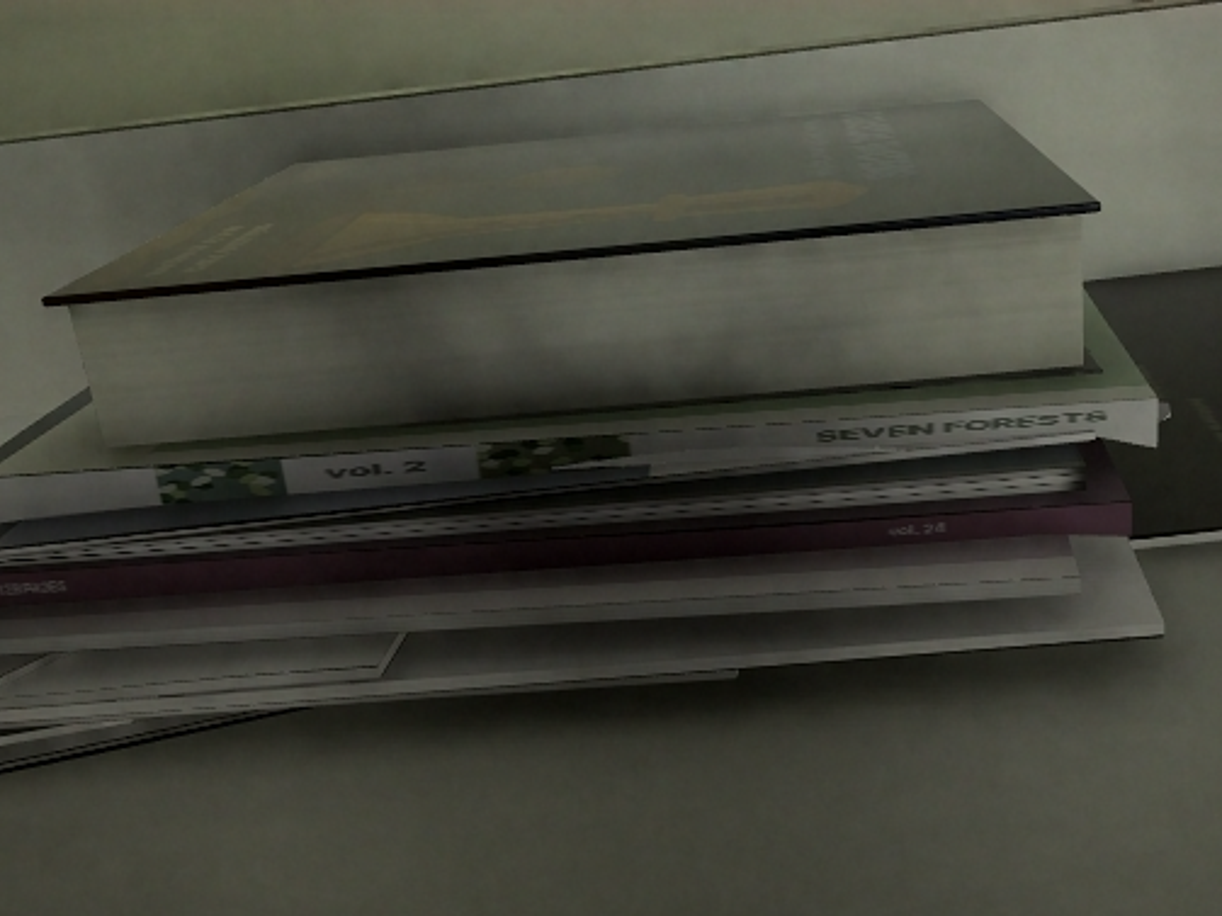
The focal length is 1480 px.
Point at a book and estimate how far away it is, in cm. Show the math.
Location: (817, 273)
Edges: (70, 313), (1080, 233)
Size in the image = √((1080 − 70)² + (313 − 233)²) = 1013 px
Real size ≈ 22.9 cm
Depth = focal length × real size ÷ size in the image = 1480 × 22.9 ÷ 1013 = 33.5 cm
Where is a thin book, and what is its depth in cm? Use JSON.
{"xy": [1118, 404], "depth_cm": 31.7}
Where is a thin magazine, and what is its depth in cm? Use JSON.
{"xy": [717, 467], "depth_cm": 32.0}
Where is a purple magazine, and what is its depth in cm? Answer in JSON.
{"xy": [972, 521], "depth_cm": 30.7}
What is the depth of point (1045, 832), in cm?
25.3
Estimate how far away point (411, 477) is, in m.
0.33
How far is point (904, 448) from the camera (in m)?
0.32
